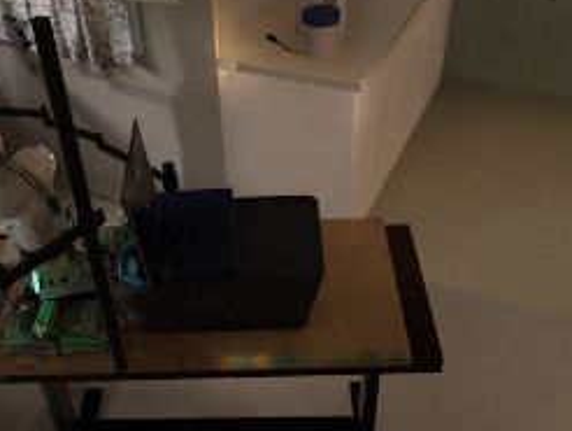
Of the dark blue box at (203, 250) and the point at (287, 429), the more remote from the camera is the point at (287, 429).
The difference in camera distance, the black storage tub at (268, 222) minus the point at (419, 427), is -0.66 m.
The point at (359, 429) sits 2.52 m from the camera.
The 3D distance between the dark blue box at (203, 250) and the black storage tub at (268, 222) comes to 0.24 m.
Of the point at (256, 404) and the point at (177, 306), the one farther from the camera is the point at (256, 404).
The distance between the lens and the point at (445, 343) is 3.09 m.
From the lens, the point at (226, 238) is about 1.96 m away.
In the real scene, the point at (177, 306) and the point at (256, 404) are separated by 1.03 m, point to point.
